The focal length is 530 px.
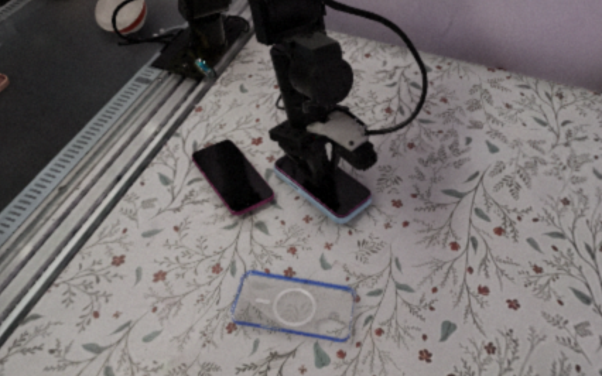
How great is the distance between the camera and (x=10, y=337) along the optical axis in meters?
0.642

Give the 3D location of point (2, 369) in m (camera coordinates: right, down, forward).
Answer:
(-0.342, 0.208, 0.616)

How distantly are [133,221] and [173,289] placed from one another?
131 millimetres

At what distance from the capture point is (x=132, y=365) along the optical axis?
619 mm

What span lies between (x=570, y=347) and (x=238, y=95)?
2.119ft

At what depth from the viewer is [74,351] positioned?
2.067 ft

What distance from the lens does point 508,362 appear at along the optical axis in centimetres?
62.0

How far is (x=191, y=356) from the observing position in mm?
625

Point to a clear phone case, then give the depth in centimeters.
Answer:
[277, 301], 66.9 centimeters

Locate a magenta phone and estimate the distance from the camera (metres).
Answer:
[218, 159], 0.825 metres

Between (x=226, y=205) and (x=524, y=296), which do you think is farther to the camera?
(x=226, y=205)

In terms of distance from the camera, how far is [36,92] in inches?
37.12

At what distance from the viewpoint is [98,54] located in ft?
3.343

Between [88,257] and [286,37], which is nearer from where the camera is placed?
[286,37]

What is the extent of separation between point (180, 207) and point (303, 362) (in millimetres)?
295

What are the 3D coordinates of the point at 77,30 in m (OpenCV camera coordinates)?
(-0.443, -0.312, 1.070)

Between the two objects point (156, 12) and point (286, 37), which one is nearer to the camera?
point (286, 37)

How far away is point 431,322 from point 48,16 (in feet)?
3.158

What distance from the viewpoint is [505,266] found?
2.326ft
